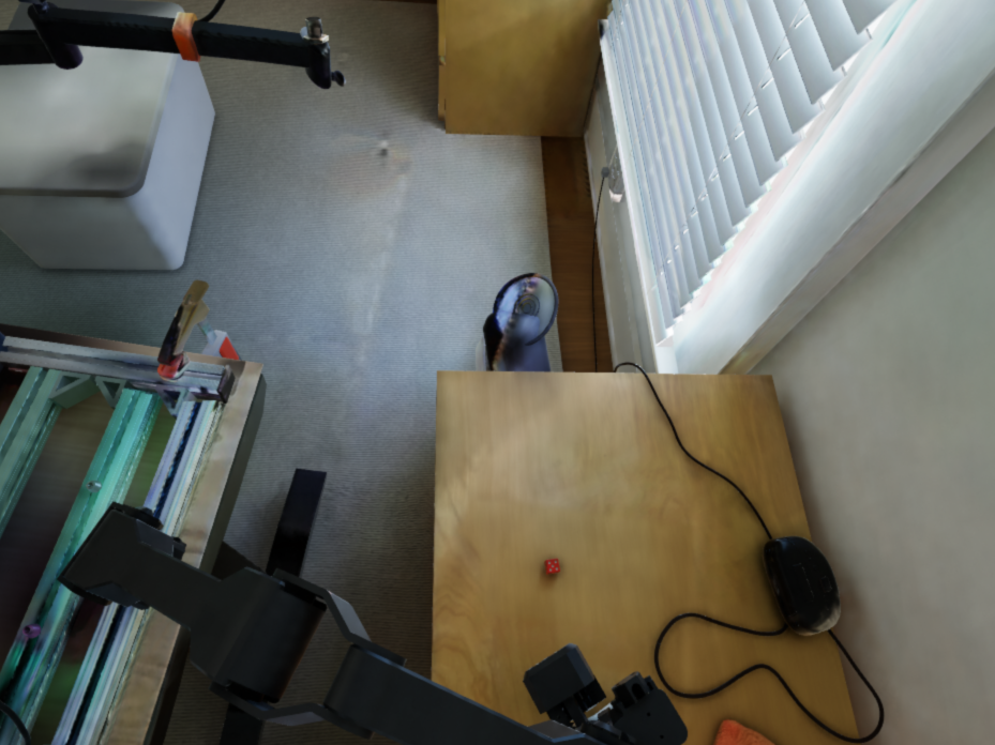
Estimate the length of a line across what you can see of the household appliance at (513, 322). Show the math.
Actual span ≈ 15.0 cm
Endpoints: (486, 319), (551, 327)
Apparent span = √((551 − 486)² + (327 − 319)²) = 65 px
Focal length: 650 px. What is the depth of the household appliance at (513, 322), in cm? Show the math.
Depth = focal length × actual span / apparent span = 650 × 15.0 / 65 = 150.0 cm
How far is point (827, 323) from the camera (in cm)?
83.3
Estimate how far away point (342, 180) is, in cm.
197.6
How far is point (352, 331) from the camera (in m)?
1.75
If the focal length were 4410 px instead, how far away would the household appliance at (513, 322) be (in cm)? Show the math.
Depth = focal length × actual span / apparent span = 4410 × 15.0 / 65 = 1017.7 cm
